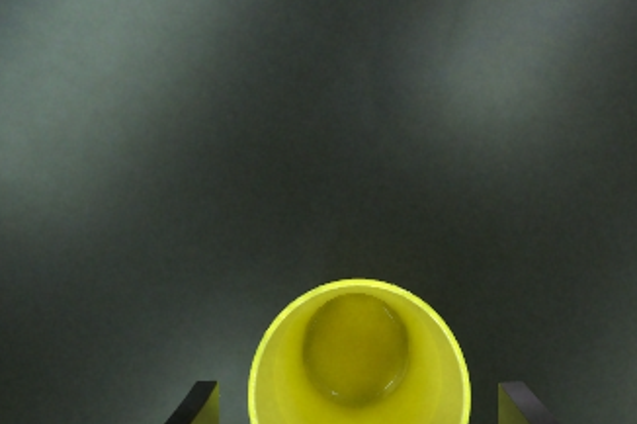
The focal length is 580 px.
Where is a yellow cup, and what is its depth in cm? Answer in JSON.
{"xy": [378, 413], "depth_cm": 26.1}
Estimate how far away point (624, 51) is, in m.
0.306
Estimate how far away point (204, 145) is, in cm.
29.9
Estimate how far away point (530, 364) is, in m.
0.281
